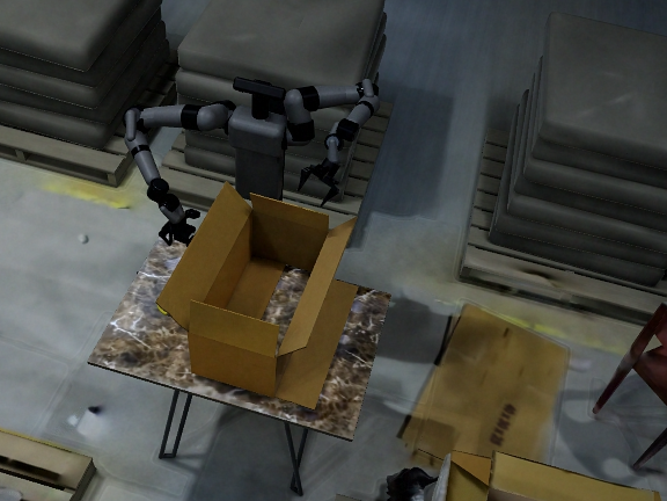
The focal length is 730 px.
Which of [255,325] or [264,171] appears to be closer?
[255,325]

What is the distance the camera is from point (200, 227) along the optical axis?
236.4 cm

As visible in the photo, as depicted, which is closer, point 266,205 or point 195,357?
point 195,357

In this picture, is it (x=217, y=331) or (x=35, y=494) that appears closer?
(x=217, y=331)

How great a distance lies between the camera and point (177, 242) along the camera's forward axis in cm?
277.7

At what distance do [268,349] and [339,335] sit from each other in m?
0.445

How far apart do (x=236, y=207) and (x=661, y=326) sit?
1.734 meters

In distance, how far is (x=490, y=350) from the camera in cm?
350.6

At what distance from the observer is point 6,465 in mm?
2822

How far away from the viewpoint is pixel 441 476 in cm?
252.8

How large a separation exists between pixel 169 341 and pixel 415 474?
3.555 ft

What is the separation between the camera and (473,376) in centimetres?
340.5

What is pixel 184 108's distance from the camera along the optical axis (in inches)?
97.28

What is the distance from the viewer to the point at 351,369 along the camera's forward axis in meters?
2.500

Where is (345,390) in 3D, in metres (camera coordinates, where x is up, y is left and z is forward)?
(-0.471, -0.041, 2.446)

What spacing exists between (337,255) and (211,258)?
1.349ft

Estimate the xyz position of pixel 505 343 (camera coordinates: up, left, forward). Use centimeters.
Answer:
(-45.7, -84.2, 354.0)
